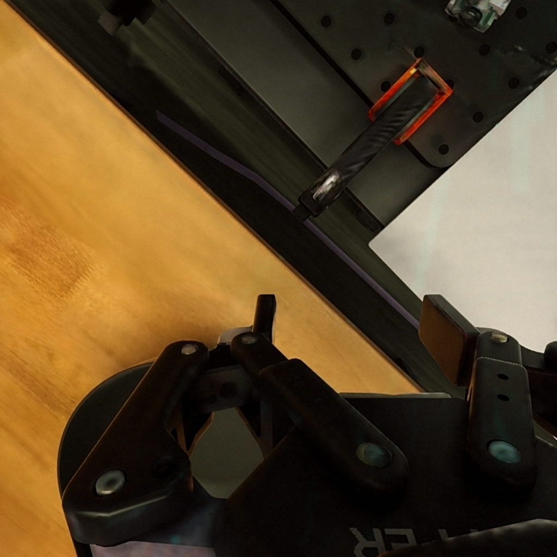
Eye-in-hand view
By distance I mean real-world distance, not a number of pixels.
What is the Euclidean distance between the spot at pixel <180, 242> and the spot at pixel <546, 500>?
241 millimetres

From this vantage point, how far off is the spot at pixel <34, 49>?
252 millimetres

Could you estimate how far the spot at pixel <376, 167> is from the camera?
242 millimetres

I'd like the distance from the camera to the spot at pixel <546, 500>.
68 millimetres

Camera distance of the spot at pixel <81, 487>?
68 millimetres

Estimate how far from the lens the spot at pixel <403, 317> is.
1003 millimetres

